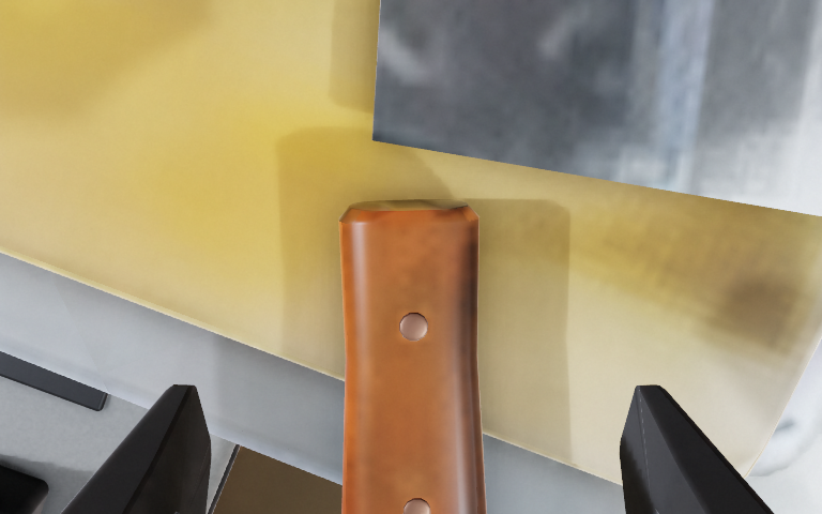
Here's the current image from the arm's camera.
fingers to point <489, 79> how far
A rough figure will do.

3 in

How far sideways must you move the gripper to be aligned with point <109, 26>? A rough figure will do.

2 in to the left

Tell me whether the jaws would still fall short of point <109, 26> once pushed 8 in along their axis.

no

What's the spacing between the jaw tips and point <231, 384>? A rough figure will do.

4 in

